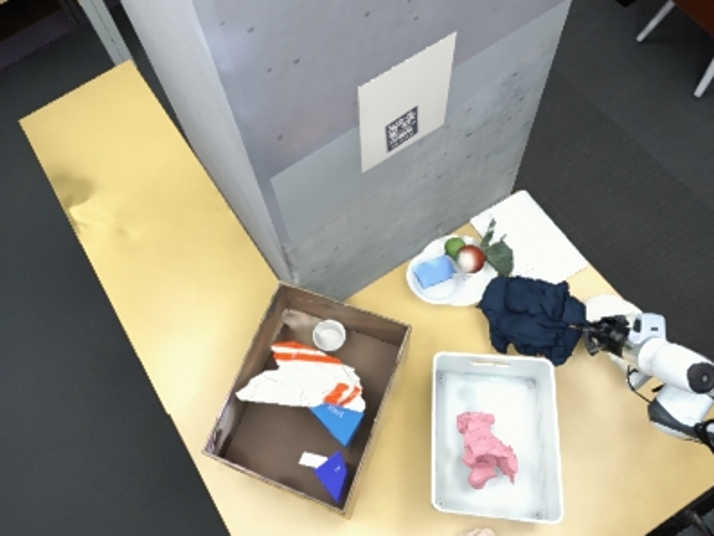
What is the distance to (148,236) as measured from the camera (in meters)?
2.092

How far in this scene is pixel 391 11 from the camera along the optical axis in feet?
3.439

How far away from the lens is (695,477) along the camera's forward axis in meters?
1.744

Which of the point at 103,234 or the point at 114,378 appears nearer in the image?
the point at 103,234

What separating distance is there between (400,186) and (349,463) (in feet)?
2.352

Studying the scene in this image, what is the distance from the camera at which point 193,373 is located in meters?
1.901

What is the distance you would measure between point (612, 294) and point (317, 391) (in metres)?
0.903

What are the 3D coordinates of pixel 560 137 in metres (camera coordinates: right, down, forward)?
(0.898, -0.587, 3.022)

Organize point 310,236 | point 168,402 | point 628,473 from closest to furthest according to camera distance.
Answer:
point 310,236 → point 628,473 → point 168,402

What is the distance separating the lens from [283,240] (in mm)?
1473

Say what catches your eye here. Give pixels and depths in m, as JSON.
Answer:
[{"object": "white box-shaped basket", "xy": [520, 412], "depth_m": 1.812}, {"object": "blue package", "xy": [340, 416], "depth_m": 1.598}, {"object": "white board", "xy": [545, 252], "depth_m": 1.995}, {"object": "dark blue shirt", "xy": [524, 319], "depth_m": 1.801}]

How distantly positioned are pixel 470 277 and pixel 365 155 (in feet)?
2.436

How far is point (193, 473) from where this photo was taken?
2501 mm

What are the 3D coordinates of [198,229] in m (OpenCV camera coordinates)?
(-0.522, -0.127, 2.094)

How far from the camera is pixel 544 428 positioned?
175.3 centimetres

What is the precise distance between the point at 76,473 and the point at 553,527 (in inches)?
70.61

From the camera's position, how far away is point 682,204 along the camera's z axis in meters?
2.860

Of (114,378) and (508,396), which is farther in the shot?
(114,378)
